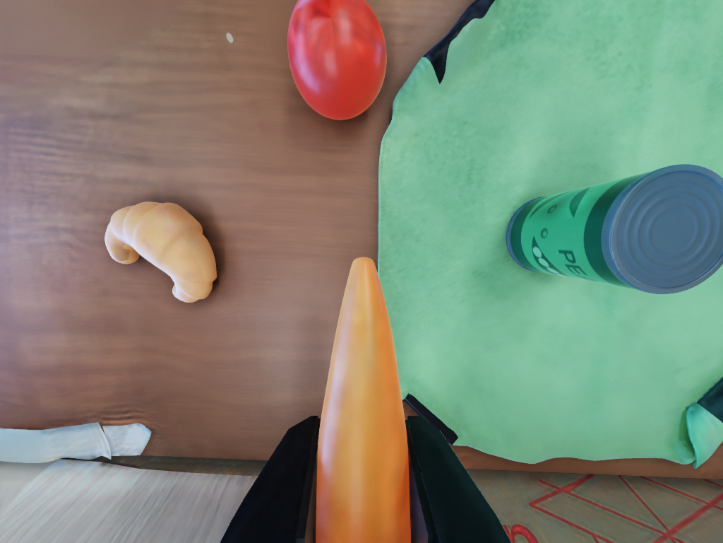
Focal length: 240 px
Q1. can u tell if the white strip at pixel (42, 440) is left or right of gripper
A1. That's left.

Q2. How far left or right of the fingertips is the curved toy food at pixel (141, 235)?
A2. My estimate is 11.0 cm to the left.

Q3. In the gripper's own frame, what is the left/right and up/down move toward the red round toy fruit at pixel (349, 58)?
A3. The in-plane displacement from the gripper axis to the red round toy fruit at pixel (349, 58) amounts to 0.5 cm to the left and 14.4 cm up.

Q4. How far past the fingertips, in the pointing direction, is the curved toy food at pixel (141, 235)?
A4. 4.4 cm along the approach axis.

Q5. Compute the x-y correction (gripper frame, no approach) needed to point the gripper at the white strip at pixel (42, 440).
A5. It's 21.2 cm to the left and 6.1 cm down in the gripper's frame.

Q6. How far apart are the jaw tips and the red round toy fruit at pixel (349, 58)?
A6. 14.7 cm, roughly.

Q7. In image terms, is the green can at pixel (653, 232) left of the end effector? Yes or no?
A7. no

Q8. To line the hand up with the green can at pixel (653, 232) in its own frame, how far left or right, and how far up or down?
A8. The alignment correction needed for the green can at pixel (653, 232) in the tool frame is 10.2 cm to the right and 7.4 cm up.

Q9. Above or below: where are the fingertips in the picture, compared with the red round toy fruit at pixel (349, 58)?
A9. In the picture, the fingertips are below the red round toy fruit at pixel (349, 58).

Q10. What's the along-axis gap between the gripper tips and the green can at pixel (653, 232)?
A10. 0.8 cm forward.

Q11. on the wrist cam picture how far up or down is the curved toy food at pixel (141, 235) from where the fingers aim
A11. 7.4 cm up.

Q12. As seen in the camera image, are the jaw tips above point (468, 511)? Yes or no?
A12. Yes.

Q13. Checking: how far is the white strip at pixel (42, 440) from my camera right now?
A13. It's roughly 15.7 cm from the lens.

